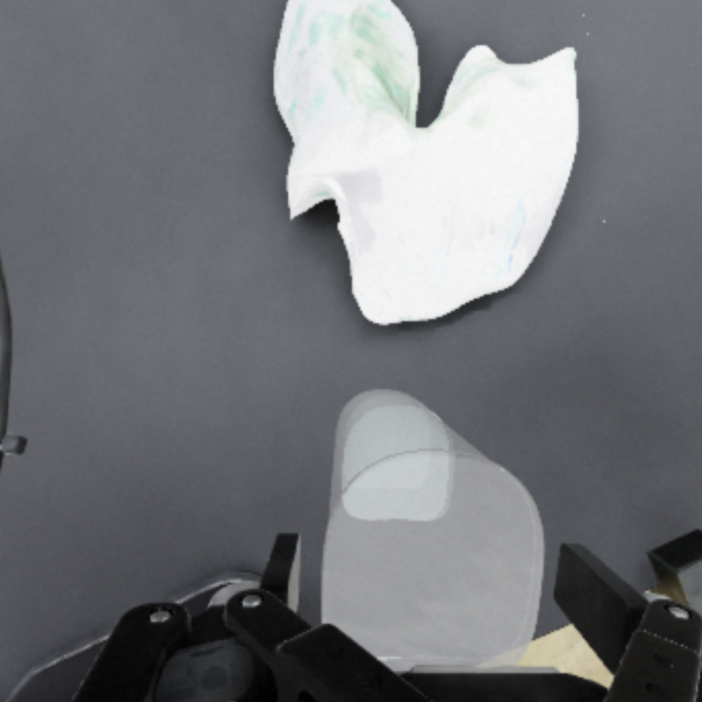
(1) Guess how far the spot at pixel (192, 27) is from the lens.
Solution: approx. 35.6 centimetres
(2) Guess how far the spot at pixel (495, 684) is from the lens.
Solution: approx. 7.3 centimetres
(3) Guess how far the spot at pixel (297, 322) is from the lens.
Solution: approx. 35.4 centimetres
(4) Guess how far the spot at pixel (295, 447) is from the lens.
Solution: approx. 35.3 centimetres
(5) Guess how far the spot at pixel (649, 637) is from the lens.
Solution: approx. 7.9 centimetres
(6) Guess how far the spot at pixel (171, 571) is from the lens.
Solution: approx. 35.1 centimetres
